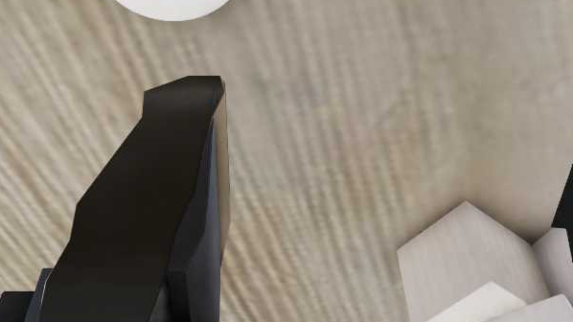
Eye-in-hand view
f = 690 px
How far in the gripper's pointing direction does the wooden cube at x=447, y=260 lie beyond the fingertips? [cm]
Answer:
5.1
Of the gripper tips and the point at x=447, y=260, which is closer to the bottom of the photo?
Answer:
the point at x=447, y=260
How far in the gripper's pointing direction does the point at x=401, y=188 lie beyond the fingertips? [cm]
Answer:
6.6
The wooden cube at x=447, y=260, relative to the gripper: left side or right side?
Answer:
right
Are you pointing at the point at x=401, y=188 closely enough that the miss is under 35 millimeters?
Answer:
no
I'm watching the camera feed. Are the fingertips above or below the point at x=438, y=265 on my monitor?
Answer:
above
